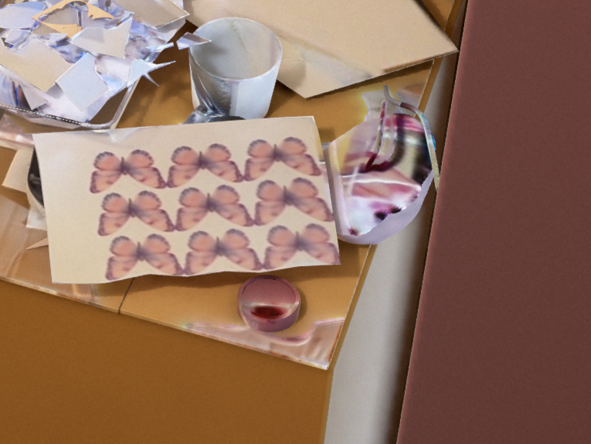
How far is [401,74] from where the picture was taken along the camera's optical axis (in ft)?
7.579

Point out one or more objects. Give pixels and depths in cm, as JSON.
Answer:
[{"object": "butterfly sheet", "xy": [161, 217], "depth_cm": 212.9}, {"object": "small round container", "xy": [276, 311], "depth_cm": 210.4}, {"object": "paper scrap", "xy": [43, 76], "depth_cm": 218.1}, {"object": "white cup", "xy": [234, 69], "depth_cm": 228.2}]

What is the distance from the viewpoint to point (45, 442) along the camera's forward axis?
2.257 m

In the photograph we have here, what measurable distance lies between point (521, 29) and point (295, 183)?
1.111 meters

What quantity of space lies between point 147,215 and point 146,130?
0.091 meters

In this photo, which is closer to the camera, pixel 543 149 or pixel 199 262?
pixel 543 149

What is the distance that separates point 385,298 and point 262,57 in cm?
23.7

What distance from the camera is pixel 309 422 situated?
2.144 meters

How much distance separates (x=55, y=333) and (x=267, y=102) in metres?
0.251

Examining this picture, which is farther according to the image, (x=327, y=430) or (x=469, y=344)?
(x=327, y=430)

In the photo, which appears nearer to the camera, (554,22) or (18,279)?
(554,22)

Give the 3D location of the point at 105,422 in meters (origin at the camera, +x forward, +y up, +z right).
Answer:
(2.217, -0.154, -0.146)

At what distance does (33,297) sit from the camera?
2143mm

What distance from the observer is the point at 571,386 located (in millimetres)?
1188

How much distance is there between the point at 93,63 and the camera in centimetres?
219.2

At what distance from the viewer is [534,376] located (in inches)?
46.65

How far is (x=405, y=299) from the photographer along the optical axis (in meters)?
2.546

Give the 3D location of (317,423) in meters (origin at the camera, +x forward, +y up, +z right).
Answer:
(2.142, -0.149, 0.016)
